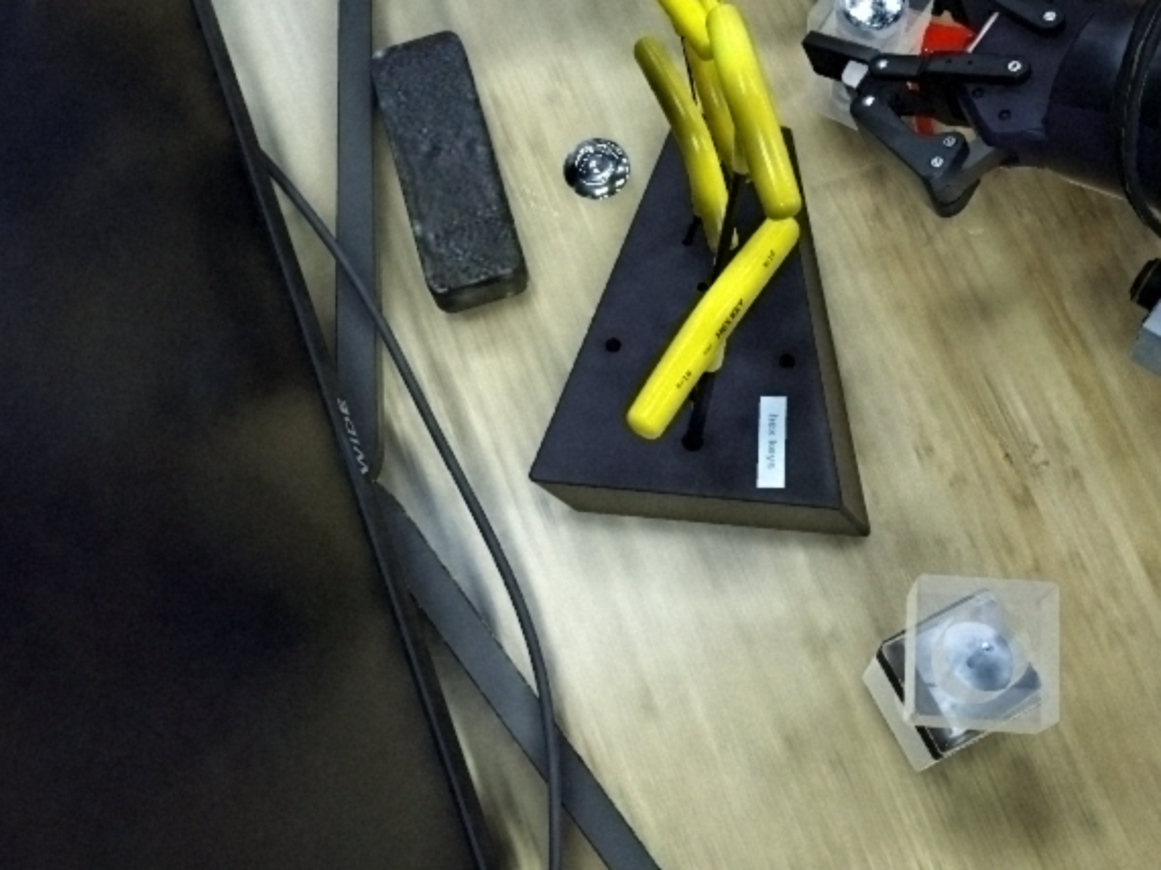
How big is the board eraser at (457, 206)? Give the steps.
Actual size: about 13.2 cm
Edge pixels: (410, 41), (485, 304)
Size in pixels = sqrt((485 - 410)^2 + (304 - 41)^2) = 273 px
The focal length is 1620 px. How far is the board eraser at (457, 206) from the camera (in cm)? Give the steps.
Depth = focal length * actual size / size in pixels = 1620 * 13.2 / 273 = 78.3 cm
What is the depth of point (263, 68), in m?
0.80
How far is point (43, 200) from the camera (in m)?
0.49
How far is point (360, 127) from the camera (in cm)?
76.7
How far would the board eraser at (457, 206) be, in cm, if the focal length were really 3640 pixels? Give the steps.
Depth = focal length * actual size / size in pixels = 3640 * 13.2 / 273 = 176.0 cm
